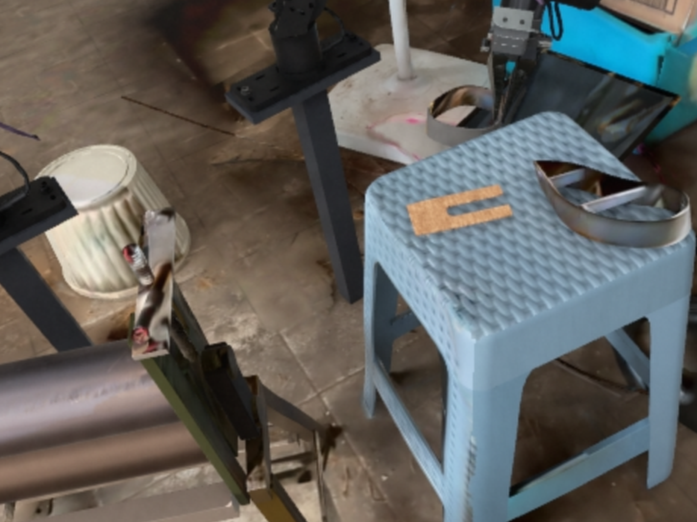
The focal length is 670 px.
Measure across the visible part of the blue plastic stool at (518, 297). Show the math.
True size ≈ 46.5 cm
Edge pixels: (442, 151), (609, 470)
Size in the image = √((609 - 442)² + (470 - 151)²) = 360 px
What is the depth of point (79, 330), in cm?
94.7
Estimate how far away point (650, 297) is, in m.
0.689
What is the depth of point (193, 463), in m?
0.689
